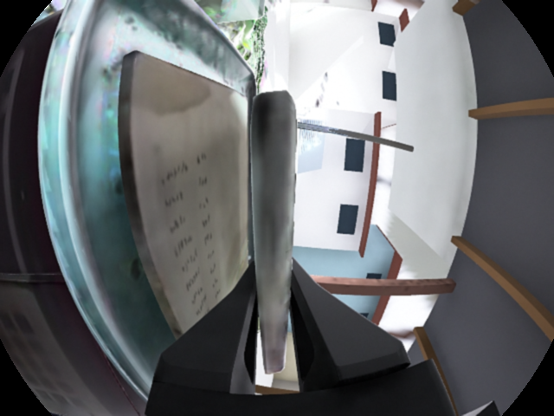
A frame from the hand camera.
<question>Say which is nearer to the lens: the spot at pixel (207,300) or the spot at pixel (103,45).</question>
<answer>The spot at pixel (103,45).</answer>
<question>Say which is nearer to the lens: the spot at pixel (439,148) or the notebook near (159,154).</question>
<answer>The notebook near (159,154).</answer>
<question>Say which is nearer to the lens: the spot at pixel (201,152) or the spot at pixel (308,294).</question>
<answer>The spot at pixel (308,294).</answer>
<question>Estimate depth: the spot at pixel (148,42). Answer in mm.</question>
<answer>69 millimetres.</answer>
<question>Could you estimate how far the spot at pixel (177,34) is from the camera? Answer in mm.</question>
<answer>85 millimetres.</answer>
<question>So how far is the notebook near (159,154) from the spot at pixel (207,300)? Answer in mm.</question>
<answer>106 millimetres.</answer>
